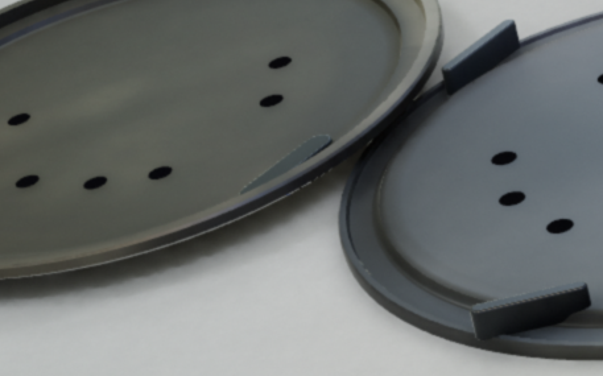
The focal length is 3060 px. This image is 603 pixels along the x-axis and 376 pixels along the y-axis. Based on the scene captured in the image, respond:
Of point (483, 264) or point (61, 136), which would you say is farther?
point (61, 136)

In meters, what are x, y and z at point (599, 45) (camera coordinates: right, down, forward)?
(0.092, -0.044, 0.946)

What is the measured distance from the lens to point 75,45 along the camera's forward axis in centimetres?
104.3

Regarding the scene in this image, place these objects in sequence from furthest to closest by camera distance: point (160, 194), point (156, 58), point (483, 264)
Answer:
1. point (156, 58)
2. point (160, 194)
3. point (483, 264)

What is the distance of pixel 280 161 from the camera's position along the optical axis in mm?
914

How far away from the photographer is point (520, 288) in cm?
83.0

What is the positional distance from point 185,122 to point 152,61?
54mm

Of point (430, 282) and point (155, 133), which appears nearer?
point (430, 282)

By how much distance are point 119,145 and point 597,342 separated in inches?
8.56

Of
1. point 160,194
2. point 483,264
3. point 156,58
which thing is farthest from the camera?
point 156,58

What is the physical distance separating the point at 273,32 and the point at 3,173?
10.5cm

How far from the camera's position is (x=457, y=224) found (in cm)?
86.9

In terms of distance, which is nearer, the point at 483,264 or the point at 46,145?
the point at 483,264

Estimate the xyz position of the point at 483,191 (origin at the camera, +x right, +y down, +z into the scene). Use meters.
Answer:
(0.052, 0.001, 0.882)

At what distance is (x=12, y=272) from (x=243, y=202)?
2.80 inches

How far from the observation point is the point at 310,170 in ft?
2.951

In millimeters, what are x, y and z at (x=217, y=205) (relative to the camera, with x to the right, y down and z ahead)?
(-25, 5, 894)

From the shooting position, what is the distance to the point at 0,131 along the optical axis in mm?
997

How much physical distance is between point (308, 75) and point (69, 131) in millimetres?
80

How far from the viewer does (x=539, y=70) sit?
37.03 inches

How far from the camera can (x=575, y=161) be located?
885 mm

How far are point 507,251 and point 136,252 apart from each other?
112mm

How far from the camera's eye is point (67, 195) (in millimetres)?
942
